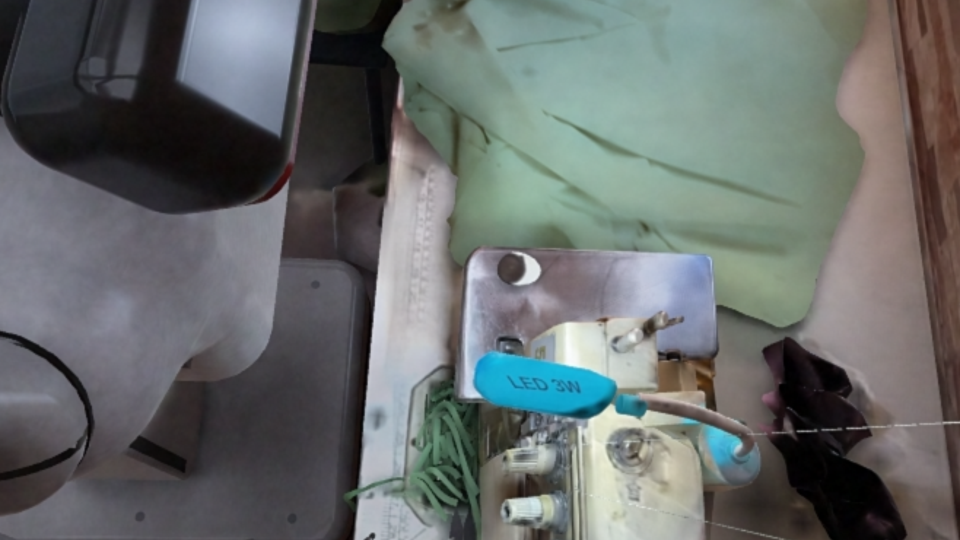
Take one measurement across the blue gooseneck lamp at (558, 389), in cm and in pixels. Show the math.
Actual span ≈ 8.0 cm
Edge pixels: (474, 374), (612, 400)
Span in pixels = √((612 - 474)² + (400 - 374)²) = 140 px
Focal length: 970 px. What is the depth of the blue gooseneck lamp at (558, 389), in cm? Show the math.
Distance from the camera = focal length × actual span / span in pixels = 970 × 8.0 / 140 = 55.4 cm
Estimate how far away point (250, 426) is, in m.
1.261
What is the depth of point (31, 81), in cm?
32.7
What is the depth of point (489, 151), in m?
0.918
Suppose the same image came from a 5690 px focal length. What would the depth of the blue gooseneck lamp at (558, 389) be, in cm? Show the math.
Distance from the camera = focal length × actual span / span in pixels = 5690 × 8.0 / 140 = 325.1 cm
